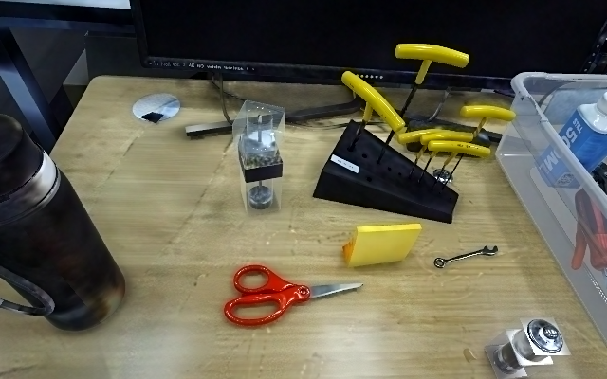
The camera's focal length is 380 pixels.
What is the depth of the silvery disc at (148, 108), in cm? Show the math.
Physical size ≈ 7.7 cm
Opposite edges: (132, 108), (179, 108)
Apparent size = 179 − 132 = 47 px
Distance from the camera = focal length × physical size / apparent size = 380 × 7.7 / 47 = 62.3 cm
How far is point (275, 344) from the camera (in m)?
0.412
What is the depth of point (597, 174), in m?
0.610
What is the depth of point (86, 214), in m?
0.344
